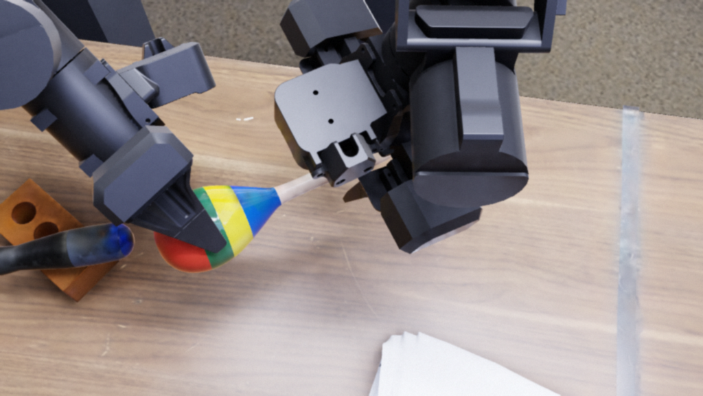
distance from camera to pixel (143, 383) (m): 0.610
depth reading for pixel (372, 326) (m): 0.632
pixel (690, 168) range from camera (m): 0.694
